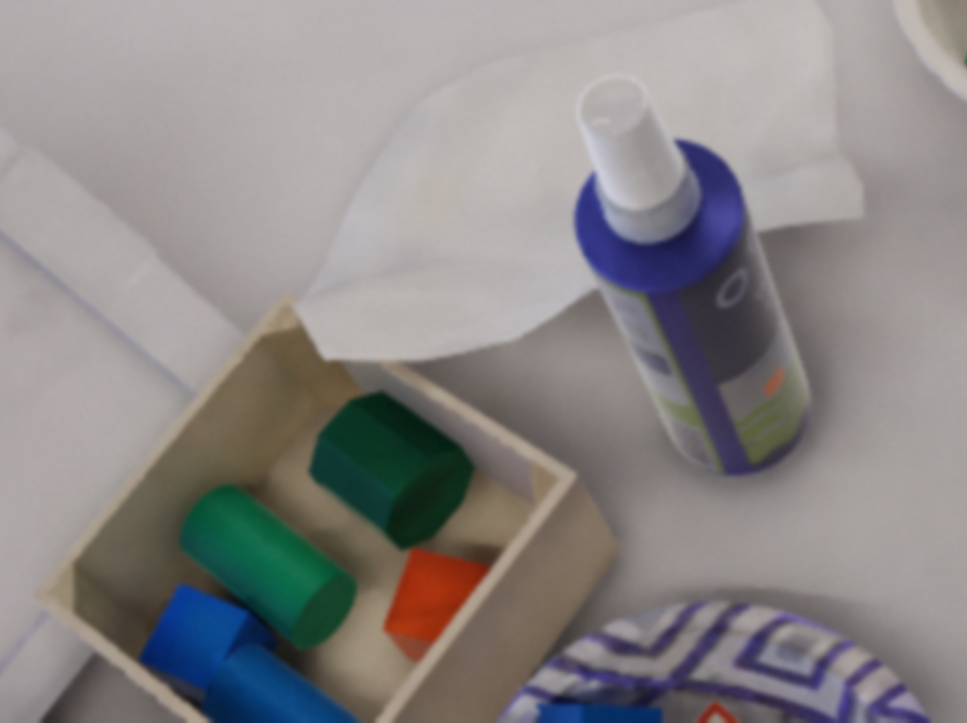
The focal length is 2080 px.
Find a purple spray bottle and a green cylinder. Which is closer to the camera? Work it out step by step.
Purple spray bottle: pixel (700, 242), depth ≈ 59.1 cm
Green cylinder: pixel (309, 590), depth ≈ 68.3 cm
Depths: 59.1 < 68.3
Answer: purple spray bottle
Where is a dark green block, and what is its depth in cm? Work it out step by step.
Location: (391, 471)
Opposite edges: (330, 421), (451, 515)
Size in the image = √((451 − 330)² + (515 − 421)²) = 153 px
Real size ≈ 5.3 cm
Distance = focal length × real size ÷ size in the image = 2080 × 5.3 ÷ 153 = 72.1 cm
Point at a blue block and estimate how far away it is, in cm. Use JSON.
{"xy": [212, 626], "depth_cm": 68.6}
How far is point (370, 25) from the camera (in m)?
0.851
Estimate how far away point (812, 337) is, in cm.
72.3
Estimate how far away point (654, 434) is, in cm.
71.9
